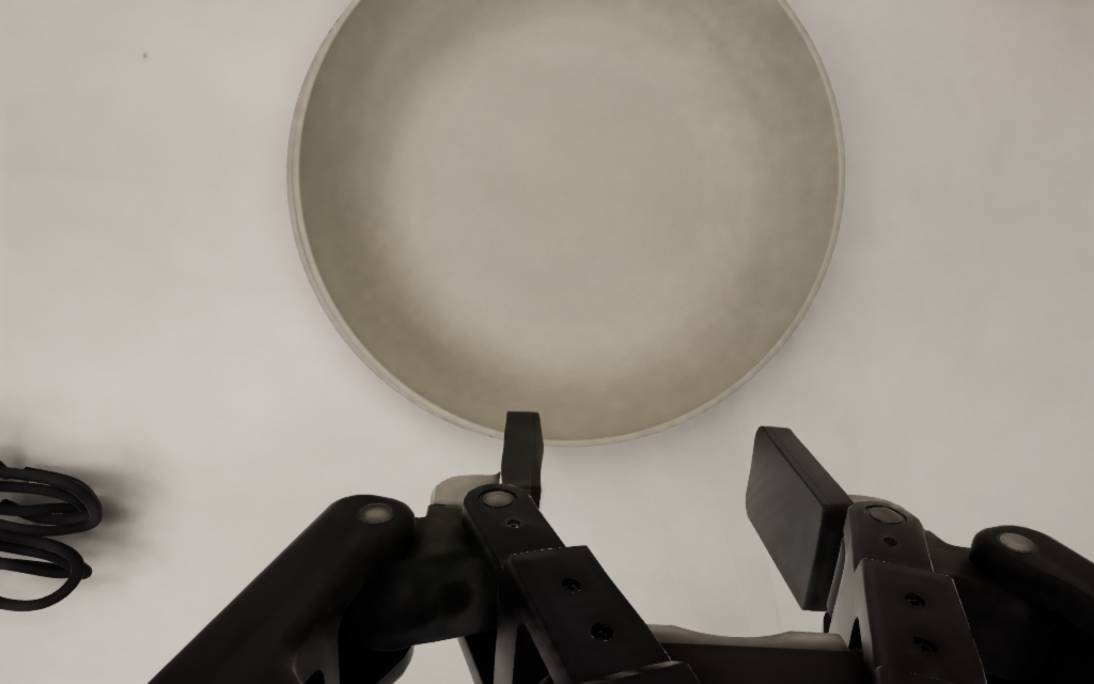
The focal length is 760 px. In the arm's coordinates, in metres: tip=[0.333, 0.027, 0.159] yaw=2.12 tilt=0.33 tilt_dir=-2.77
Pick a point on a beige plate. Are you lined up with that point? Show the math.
Beige plate: at (292, 199)
Spot straight below the gripper: (562, 416)
Error right in the picture ≈ -0.112 m
Error up in the picture ≈ 0.079 m
Picture right, in the arm's axes = (cos(yaw), sin(yaw)) = (cos(2.12), sin(2.12)) = (-0.522, 0.853)
Picture up, in the arm's axes = (-sin(yaw), cos(yaw)) = (-0.853, -0.522)
Move = error right * picture right + error up * picture up = -0.112 * (-0.522, 0.853) + 0.079 * (-0.853, -0.522) = (-0.009, -0.137) m
Goal = tip + move = (0.333, 0.027) + (-0.009, -0.137) = (0.324, -0.110) m
Length of the move = sqrt((-0.009)^2 + (-0.137)^2) = 0.137 m
Lined up (within 0.02 m)? 0.137 >= 0.02, so no
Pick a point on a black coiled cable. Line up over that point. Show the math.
Black coiled cable: at (88, 507)
Spot straight below the gripper: (562, 416)
Error right in the picture ≈ -0.184 m
Error up in the picture ≈ -0.044 m
Picture right, in the arm's axes = (cos(yaw), sin(yaw)) = (cos(2.12), sin(2.12)) = (-0.522, 0.853)
Picture up, in the arm's axes = (-sin(yaw), cos(yaw)) = (-0.853, -0.522)
Move = error right * picture right + error up * picture up = -0.184 * (-0.522, 0.853) + (-0.044) * (-0.853, -0.522) = (0.134, -0.134) m
Goal = tip + move = (0.333, 0.027) + (0.134, -0.134) = (0.467, -0.107) m
Length of the move = sqrt(0.134^2 + (-0.134)^2) = 0.190 m
Already lined up (within 0.02 m)? 0.190 >= 0.02, so no
